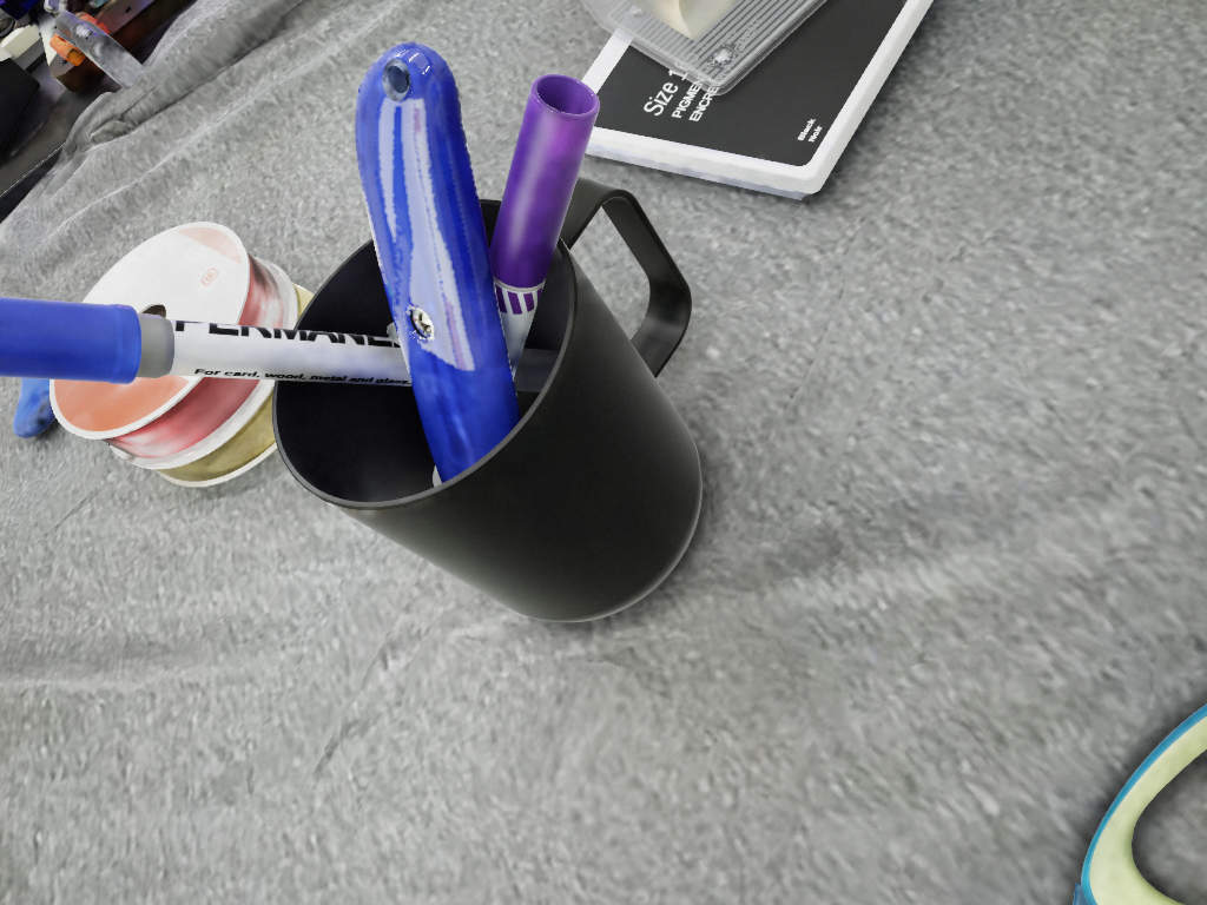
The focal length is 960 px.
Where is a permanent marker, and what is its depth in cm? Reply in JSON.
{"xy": [170, 344], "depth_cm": 20.8}
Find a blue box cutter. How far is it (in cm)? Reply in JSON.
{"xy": [468, 390], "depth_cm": 22.0}
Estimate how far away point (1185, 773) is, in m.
0.215
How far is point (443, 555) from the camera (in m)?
0.231
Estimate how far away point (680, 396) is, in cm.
31.5
